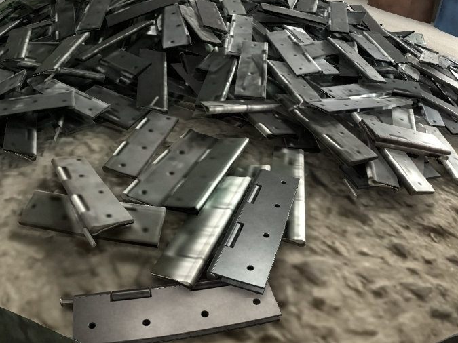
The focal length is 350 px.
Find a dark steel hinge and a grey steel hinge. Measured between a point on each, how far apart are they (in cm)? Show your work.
Dark steel hinge: at (109, 323), depth ≈ 17.0 cm
Grey steel hinge: at (254, 265), depth ≈ 21.2 cm
Gap in the image plane ≈ 8.5 cm
Depth gap = 21.2 − 17.0 = 4.2 cm
Straight-line distance = √(gap in the image plane² + depth gap²) = √(8.5² + 4.2²) = 9.5 cm
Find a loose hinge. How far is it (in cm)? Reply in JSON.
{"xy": [182, 264], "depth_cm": 20.9}
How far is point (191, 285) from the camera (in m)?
0.195
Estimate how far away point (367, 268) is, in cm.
24.5
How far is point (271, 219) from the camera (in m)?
0.249
